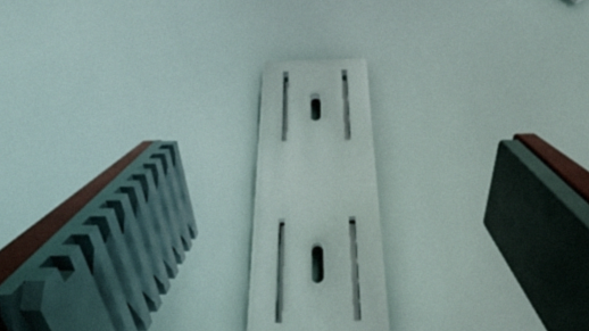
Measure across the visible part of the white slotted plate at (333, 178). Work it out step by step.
Physical size ≈ 4.1 cm
Edge pixels: (254, 203), (378, 199)
Size in pixels = √((378 − 254)² + (203 − 199)²) = 124 px
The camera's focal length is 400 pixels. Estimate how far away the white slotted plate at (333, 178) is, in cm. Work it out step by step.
Distance = focal length × physical size ÷ size in pixels = 400 × 4.1 ÷ 124 = 13.2 cm
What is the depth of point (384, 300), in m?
0.118
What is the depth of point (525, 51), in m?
0.171
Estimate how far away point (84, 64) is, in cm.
17.0
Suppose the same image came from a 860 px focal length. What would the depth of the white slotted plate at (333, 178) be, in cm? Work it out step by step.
Distance = focal length × physical size ÷ size in pixels = 860 × 4.1 ÷ 124 = 28.4 cm
